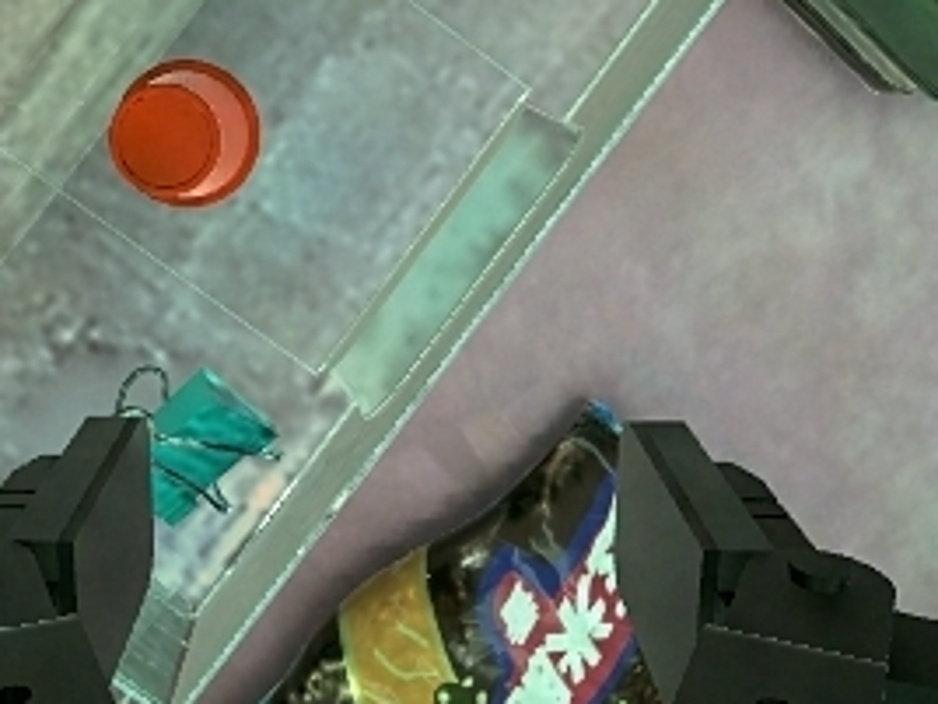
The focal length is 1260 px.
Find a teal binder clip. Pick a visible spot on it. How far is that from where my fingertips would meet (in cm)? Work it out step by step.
Where the fingertips would meet: pixel (382, 502), depth ≈ 15.2 cm
Teal binder clip: pixel (201, 422), depth ≈ 26.2 cm
Ahead = object depth - fingertip depth = 26.2 - 15.2 = 11.0 cm
Right of the fingertips ≈ -3.3 cm
Down from the fingertips ≈ 0.3 cm
Distance = √(ahead² + right² + down²) = √(11.0² + (-3.3)² + 0.3²) = 11.5 cm
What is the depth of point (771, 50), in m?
0.39
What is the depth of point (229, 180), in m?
0.27
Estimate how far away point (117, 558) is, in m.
0.14
